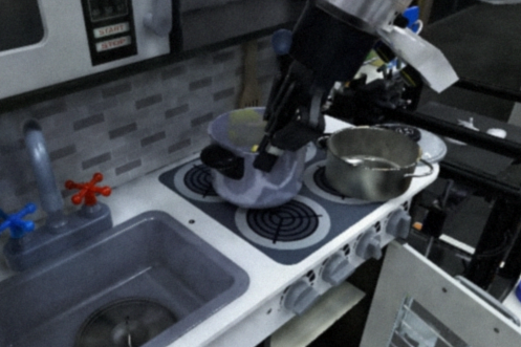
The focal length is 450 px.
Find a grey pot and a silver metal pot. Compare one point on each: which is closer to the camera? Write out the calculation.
Grey pot: at (244, 180), depth ≈ 53.2 cm
Silver metal pot: at (385, 165), depth ≈ 66.0 cm
Compare the depths: 53.2 < 66.0
Answer: grey pot
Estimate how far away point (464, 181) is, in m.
0.721
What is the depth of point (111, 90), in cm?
57.0
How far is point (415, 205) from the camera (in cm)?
66.3
